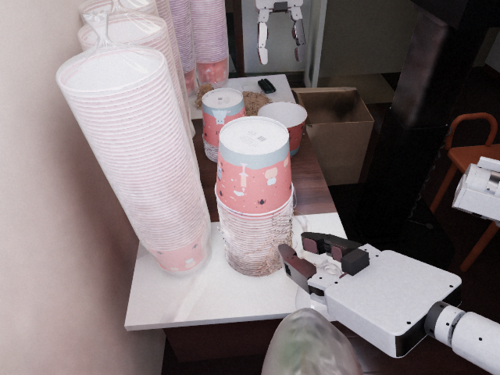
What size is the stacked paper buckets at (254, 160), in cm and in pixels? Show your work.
Physical size ≈ 20.0 cm
Endpoints: (254, 116), (254, 215)
Apparent size = 215 − 116 = 99 px
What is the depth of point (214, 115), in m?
1.014
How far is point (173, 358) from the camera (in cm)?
125.3
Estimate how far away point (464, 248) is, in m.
1.571
